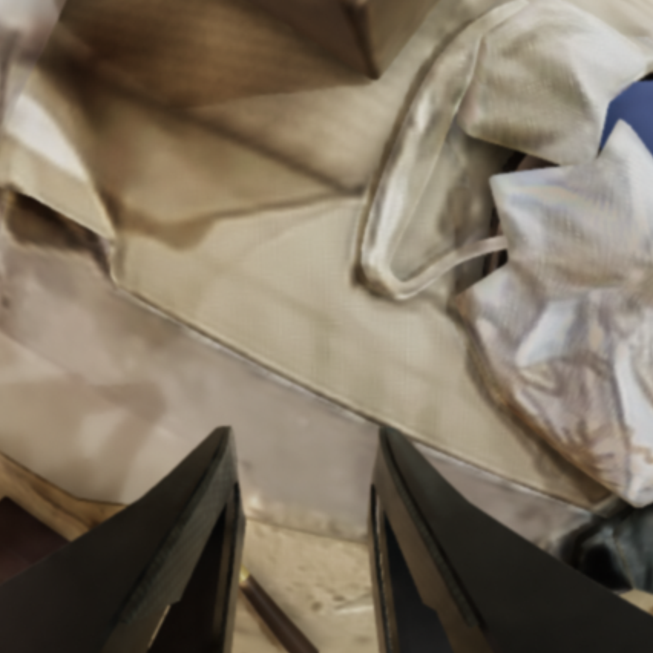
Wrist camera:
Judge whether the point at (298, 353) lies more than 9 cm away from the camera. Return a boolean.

true

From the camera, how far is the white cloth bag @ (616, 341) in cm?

14.3 cm

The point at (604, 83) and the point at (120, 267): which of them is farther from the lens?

the point at (120, 267)

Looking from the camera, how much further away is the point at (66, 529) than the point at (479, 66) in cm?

8.0 cm

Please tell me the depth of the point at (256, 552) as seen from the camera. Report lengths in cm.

21.5 cm

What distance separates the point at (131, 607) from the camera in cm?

4.0 cm

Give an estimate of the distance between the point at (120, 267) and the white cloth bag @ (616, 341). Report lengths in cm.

19.2 cm

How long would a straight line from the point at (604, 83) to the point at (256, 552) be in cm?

24.9 cm

